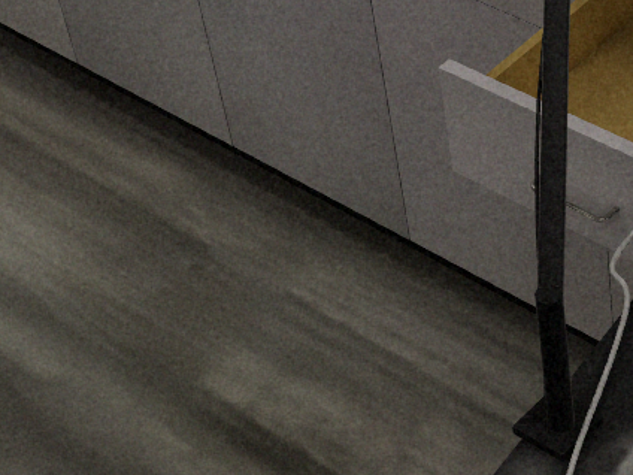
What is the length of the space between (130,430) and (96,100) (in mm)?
834

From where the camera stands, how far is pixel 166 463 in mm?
3045

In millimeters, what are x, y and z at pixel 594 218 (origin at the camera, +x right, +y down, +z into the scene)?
(305, -20, 2212)

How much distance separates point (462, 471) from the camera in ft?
9.671

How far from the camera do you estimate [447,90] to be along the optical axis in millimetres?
2323

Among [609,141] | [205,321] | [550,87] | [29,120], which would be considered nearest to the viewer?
[550,87]

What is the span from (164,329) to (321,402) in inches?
12.68

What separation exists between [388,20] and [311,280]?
60.5 cm

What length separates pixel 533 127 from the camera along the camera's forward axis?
2.245 m

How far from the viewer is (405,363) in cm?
312.1

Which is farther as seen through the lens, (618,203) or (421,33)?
(421,33)

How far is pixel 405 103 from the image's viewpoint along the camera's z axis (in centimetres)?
292.2

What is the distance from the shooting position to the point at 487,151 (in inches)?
92.05

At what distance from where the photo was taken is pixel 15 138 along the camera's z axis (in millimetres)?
3675

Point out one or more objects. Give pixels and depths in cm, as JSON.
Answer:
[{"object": "white cord", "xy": [615, 256], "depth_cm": 198.3}, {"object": "base cabinet door", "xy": [318, 26], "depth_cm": 296.3}]

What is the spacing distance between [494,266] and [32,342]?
79.0 cm

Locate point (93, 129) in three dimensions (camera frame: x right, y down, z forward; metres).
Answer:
(-0.406, -0.197, 3.660)

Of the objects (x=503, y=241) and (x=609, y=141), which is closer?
(x=609, y=141)
